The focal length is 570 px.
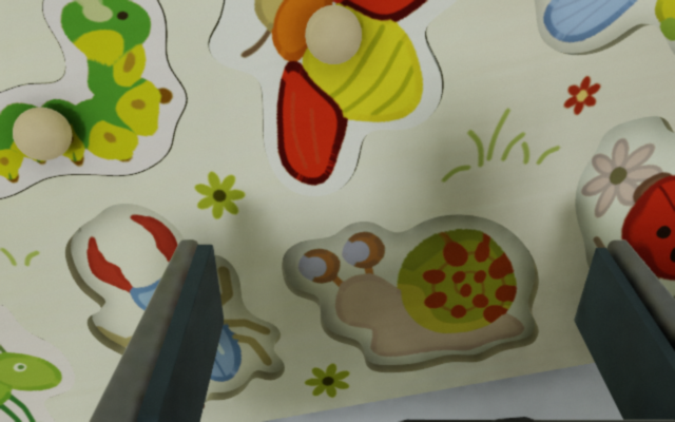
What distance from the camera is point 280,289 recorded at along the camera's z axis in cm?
15.9

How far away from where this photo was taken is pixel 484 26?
0.131m

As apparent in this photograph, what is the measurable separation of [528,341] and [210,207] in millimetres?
99

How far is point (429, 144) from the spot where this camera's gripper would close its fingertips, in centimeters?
3.9

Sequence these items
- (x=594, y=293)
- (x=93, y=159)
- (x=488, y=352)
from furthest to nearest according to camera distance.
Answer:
(x=488, y=352) > (x=93, y=159) > (x=594, y=293)

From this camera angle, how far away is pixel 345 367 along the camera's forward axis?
0.169m

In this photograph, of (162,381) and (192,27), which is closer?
(162,381)

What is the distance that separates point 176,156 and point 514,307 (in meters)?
0.103

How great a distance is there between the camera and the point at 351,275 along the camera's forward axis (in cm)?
16.1

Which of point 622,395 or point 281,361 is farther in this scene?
point 281,361

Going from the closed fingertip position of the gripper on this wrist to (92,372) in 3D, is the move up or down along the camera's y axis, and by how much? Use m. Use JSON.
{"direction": "down", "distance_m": 0.033}

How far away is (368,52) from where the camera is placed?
0.133 metres

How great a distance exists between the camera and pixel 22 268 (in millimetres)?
156

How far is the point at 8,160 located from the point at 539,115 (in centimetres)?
13.3

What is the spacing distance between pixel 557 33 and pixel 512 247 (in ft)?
0.186

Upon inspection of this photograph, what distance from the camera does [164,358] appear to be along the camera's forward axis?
90 millimetres

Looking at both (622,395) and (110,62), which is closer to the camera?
(622,395)

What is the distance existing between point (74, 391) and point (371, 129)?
0.120 metres

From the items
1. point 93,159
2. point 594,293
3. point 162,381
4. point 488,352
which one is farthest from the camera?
point 488,352

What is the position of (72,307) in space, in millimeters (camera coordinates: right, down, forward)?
(-75, 27, 161)

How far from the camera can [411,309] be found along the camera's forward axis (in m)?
0.165

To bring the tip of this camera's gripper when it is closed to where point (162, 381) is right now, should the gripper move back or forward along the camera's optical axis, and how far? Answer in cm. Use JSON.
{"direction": "back", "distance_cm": 3.6}

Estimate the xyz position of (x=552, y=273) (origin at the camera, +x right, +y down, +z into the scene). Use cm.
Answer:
(5.9, 1.7, 15.6)

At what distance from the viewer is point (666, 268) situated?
6.28 inches

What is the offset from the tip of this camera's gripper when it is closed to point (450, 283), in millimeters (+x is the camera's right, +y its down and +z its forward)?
(19, 5, 40)

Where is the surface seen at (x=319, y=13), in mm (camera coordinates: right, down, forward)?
(-4, -42, 121)

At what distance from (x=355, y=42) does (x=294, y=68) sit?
19 millimetres
